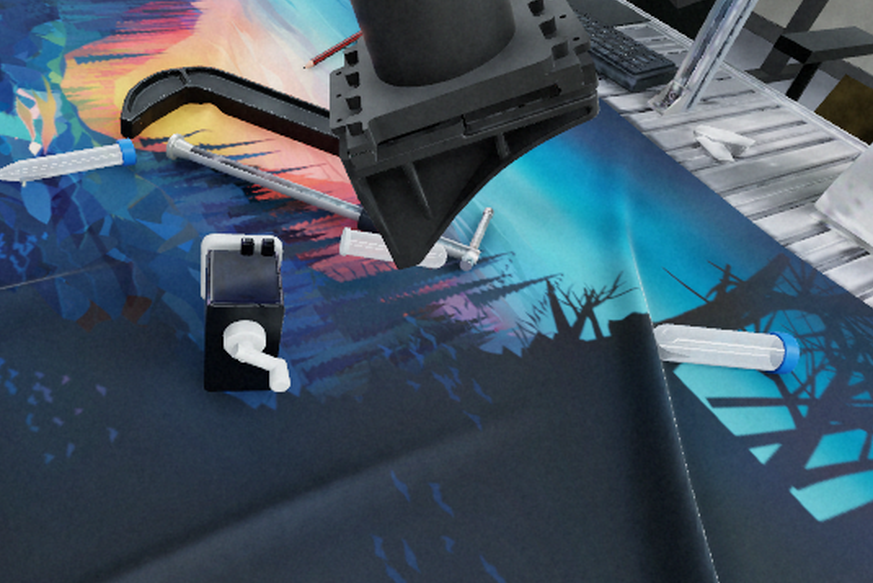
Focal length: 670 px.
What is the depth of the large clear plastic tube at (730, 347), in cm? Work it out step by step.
Actual span ≈ 9.8 cm
Edge pixels: (656, 341), (784, 353)
Apparent span = sqrt((784 - 656)^2 + (353 - 341)^2) = 129 px
Distance from the camera = focal length * actual span / apparent span = 670 * 9.8 / 129 = 50.9 cm
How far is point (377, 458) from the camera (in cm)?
40.9
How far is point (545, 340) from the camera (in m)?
0.51
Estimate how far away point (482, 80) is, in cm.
23.9
